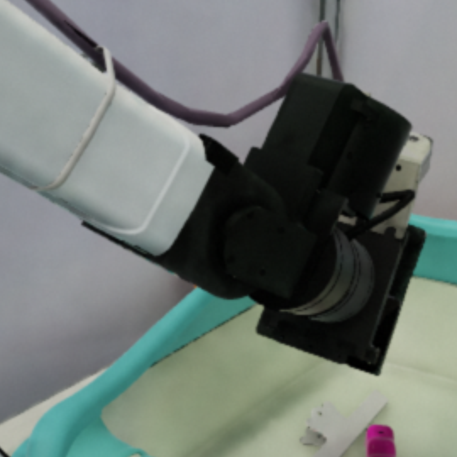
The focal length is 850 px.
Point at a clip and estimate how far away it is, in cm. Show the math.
Pixel: (322, 430)
Opposite edges: (311, 418), (348, 449)
Size in the image = √((348 − 311)² + (449 − 418)²) = 48 px
Real size ≈ 4.0 cm
Distance from the camera = focal length × real size ÷ size in the image = 850 × 4.0 ÷ 48 = 70.8 cm
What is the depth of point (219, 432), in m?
0.712
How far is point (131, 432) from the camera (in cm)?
61.9
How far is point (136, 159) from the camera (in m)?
0.343
